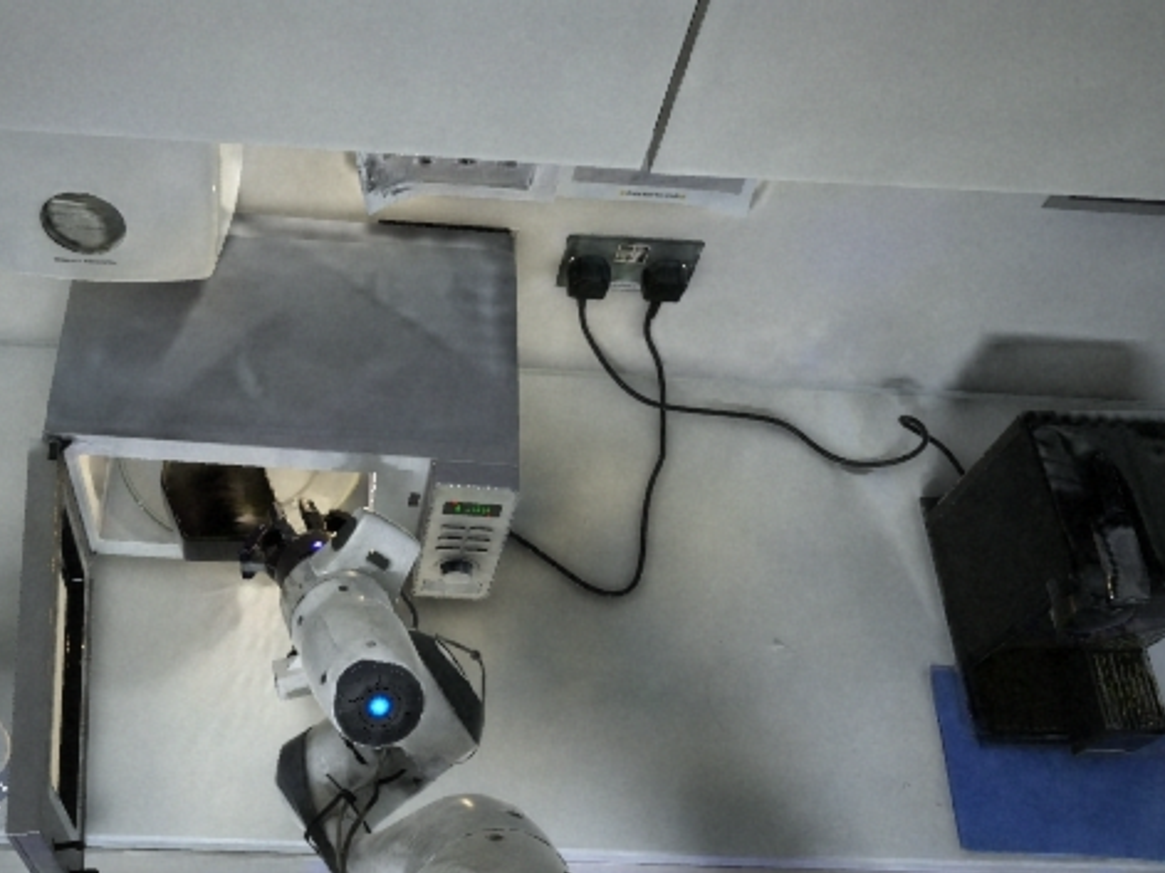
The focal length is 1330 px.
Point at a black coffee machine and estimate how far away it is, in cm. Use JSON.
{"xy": [1104, 555], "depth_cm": 122.1}
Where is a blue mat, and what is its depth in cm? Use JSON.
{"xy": [1007, 800], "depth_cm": 136.1}
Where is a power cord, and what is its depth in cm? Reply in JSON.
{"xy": [923, 434], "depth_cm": 149.1}
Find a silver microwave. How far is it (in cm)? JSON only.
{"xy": [345, 298], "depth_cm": 129.4}
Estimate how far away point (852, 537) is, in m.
1.507
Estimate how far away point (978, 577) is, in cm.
140.2
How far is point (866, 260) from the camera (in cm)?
140.5
